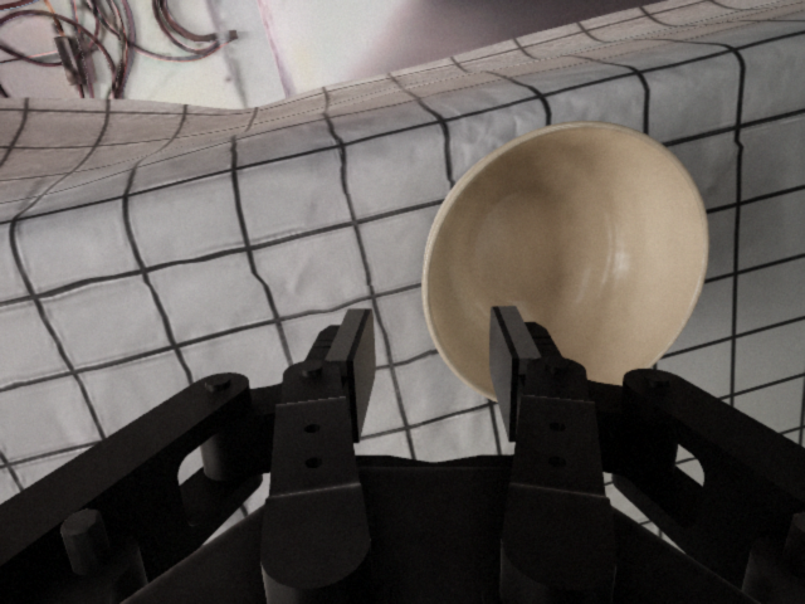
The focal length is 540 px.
<question>The gripper must shift which way to line up with the surface at (x=62, y=373), left or right?
[A] left
[B] right</question>
<answer>A</answer>
<question>What's the straight-line gap from fingertip to the surface at (x=209, y=272)?
[A] 13cm
[B] 26cm
[C] 3cm
[D] 7cm</question>
<answer>A</answer>
<question>Sideways and up-down adjustment to point the claw at the surface at (x=647, y=81)?
[A] 10cm right, then 8cm down
[B] 10cm right, then 8cm up
[C] 10cm left, then 8cm up
[D] 10cm left, then 8cm down</question>
<answer>B</answer>
<question>How far ahead of the fingertips, along the gripper's axis, is the surface at (x=647, y=81)?
[A] 20cm
[B] 13cm</question>
<answer>B</answer>
<question>For this image, determine the depth of the surface at (x=62, y=373).
[A] 25cm
[B] 15cm
[C] 40cm</question>
<answer>A</answer>
